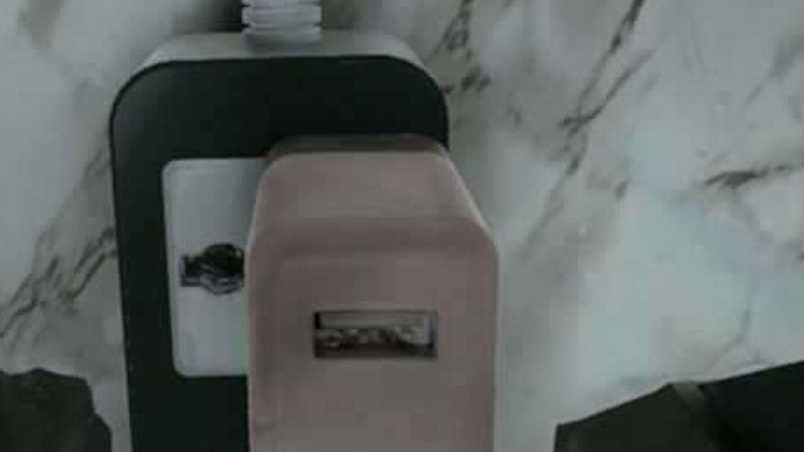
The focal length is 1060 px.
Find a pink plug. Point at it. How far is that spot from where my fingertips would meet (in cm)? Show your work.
Where the fingertips would meet: at (349, 409), depth ≈ 10.6 cm
Pink plug: at (361, 317), depth ≈ 11.0 cm
Ahead = object depth − fingertip depth = 11.0 − 10.6 = 0.4 cm
Right of the fingertips ≈ 0.1 cm
Down from the fingertips ≈ -0.8 cm
Total distance = √(ahead² + right² + down²) = √(0.4² + 0.1² + (-0.8)²) = 0.9 cm
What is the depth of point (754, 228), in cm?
18.9
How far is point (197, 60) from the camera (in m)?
0.150
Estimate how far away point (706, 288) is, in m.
0.191
